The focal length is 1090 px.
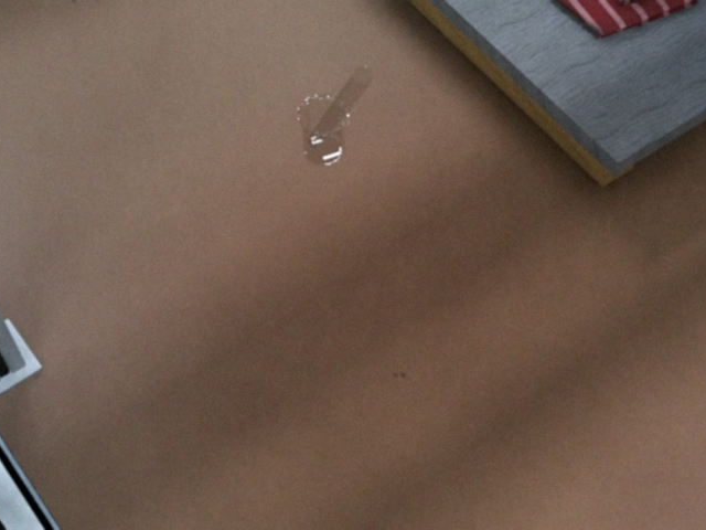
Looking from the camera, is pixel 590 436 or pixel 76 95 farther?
pixel 76 95

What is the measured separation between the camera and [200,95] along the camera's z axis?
1126mm

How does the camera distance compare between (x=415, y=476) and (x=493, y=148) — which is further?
(x=493, y=148)

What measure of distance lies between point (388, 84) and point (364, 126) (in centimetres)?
6.3

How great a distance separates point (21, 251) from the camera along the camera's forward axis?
1018mm

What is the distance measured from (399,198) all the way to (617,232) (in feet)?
0.686

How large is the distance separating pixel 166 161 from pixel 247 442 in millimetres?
315

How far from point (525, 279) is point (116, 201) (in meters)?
0.399

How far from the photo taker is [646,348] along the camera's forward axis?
0.972 meters

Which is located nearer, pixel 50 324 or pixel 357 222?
pixel 50 324

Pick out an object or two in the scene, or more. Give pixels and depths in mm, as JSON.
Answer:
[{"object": "clear cylinder", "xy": [344, 101], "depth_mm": 985}]

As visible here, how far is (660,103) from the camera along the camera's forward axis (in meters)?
1.031

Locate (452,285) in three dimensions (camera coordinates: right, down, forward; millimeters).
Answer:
(92, 19, 1005)

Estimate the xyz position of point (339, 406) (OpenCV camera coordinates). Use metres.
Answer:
(-0.012, 0.122, 0.936)

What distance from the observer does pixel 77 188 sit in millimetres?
1059

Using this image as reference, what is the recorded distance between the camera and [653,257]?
102.5cm

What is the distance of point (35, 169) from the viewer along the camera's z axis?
3.512ft

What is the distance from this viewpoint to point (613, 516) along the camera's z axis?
88.7 cm
